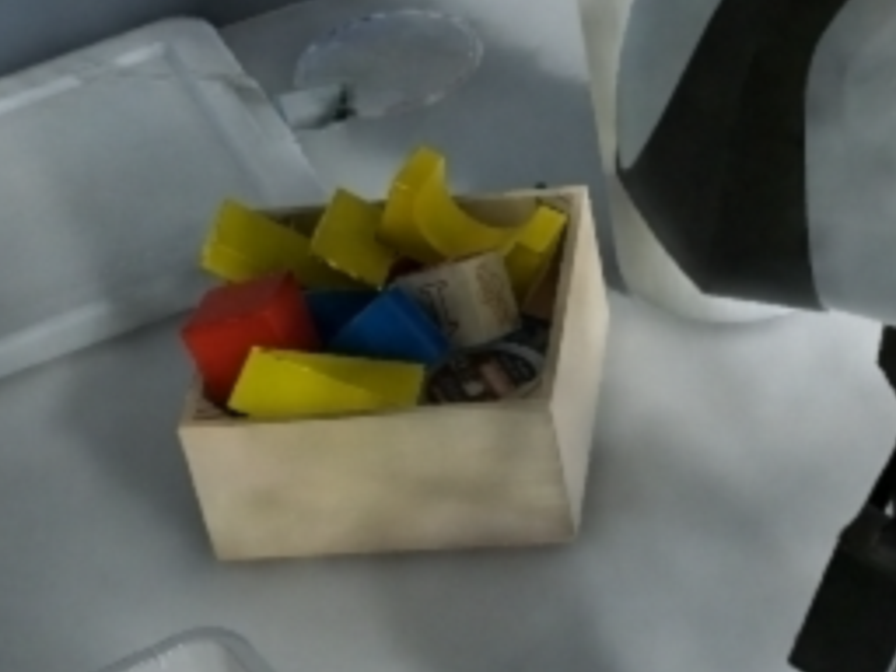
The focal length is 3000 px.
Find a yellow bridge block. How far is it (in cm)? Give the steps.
Position in the image: (428, 218)
Endpoints: (389, 189), (548, 265)
Size in pixels = sqrt((548 - 389)^2 + (265 - 189)^2) = 176 px
Actual size: about 6.4 cm
Depth = focal length * actual size / size in pixels = 3000 * 6.4 / 176 = 109.1 cm
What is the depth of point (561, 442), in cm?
103.2
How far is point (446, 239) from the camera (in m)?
1.095
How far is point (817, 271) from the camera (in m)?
0.620
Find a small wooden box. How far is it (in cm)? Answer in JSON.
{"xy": [519, 484], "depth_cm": 103.7}
